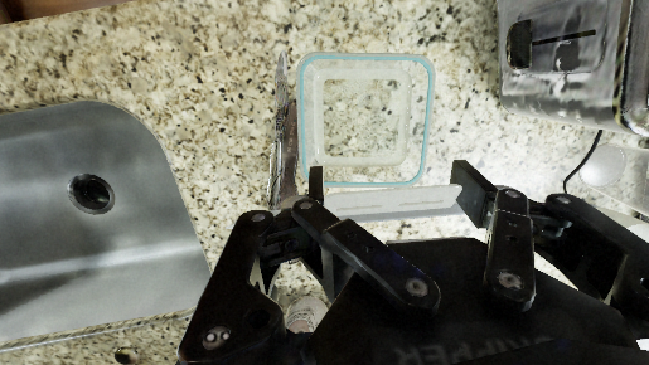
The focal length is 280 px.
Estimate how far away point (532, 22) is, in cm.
29.6
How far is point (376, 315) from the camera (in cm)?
7.3
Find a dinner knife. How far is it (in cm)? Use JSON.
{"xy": [279, 120], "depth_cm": 39.2}
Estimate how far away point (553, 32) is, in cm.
27.5
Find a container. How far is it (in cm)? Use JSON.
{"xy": [398, 105], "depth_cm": 39.2}
